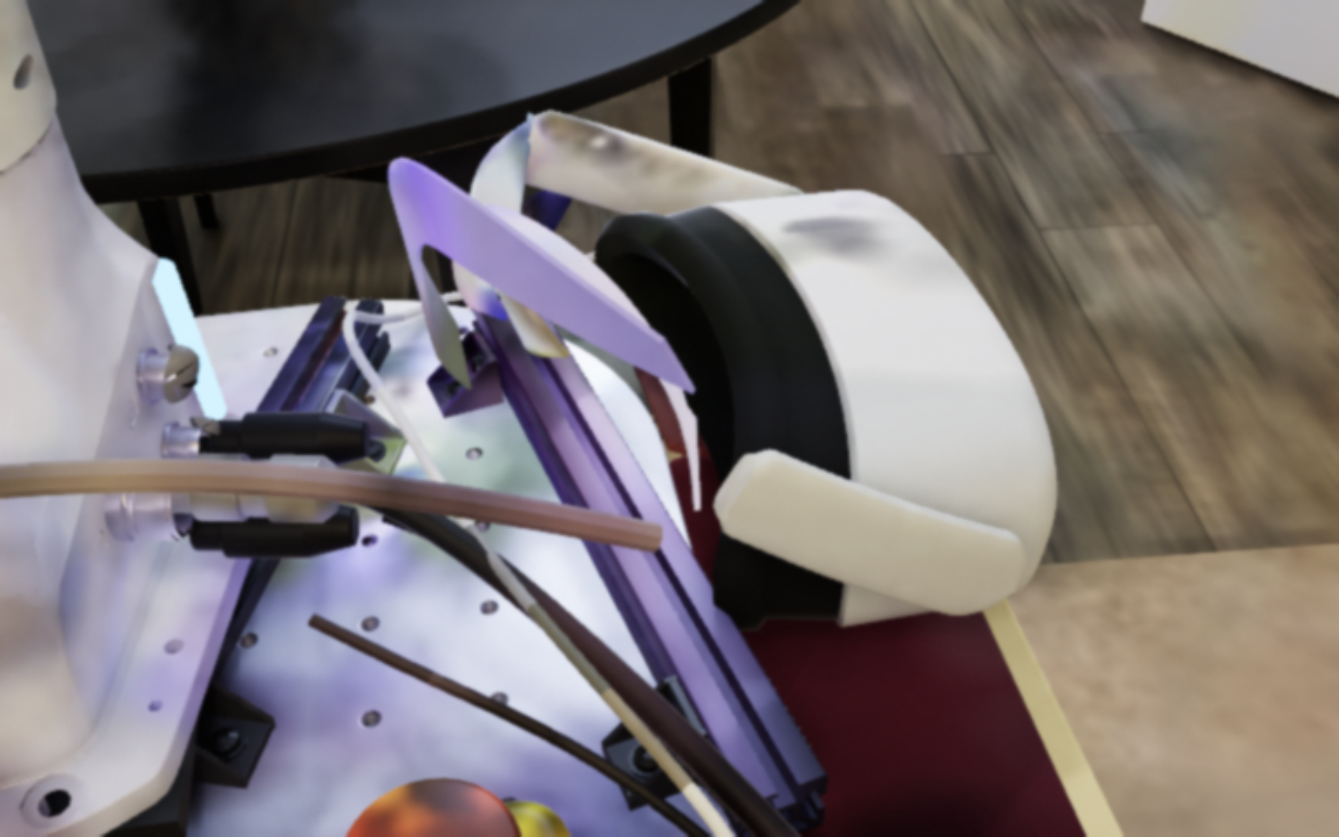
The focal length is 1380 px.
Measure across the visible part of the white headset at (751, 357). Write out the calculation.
Actual size ≈ 25.0 cm
Edge pixels: (502, 138), (1017, 592)
Size in the image = sqrt((1017 - 502)^2 + (592 - 138)^2) = 687 px
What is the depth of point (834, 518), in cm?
40.3
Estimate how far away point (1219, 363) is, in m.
1.792
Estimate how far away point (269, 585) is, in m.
0.482
